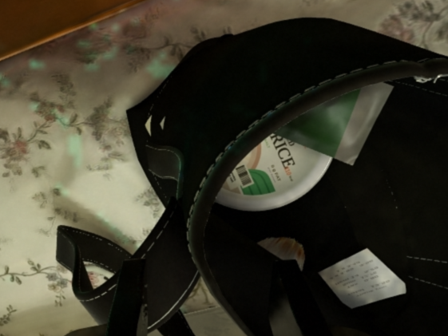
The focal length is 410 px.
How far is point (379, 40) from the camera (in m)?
0.20
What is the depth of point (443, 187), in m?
0.39
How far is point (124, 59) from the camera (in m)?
0.42
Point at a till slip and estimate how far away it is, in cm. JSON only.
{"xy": [370, 273], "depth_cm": 44.6}
